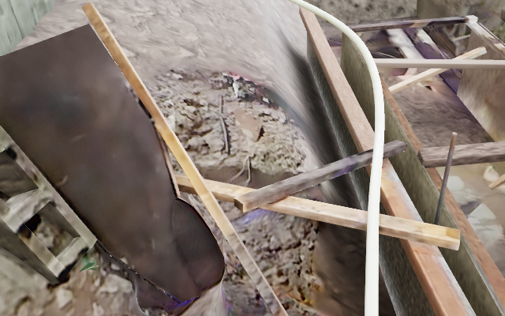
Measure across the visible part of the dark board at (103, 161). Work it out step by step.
Actual size ≈ 57.4 cm
Edges: (26, 47), (196, 297)
Size in pixels = √((196 − 26)² + (297 − 47)²) = 302 px
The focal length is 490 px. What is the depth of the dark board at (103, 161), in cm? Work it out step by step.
Depth = focal length × actual size ÷ size in pixels = 490 × 57.4 ÷ 302 = 93.1 cm
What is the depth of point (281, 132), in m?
1.306
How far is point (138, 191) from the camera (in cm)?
95.0
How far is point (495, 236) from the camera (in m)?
1.672
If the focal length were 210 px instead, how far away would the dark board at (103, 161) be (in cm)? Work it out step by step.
Depth = focal length × actual size ÷ size in pixels = 210 × 57.4 ÷ 302 = 39.9 cm
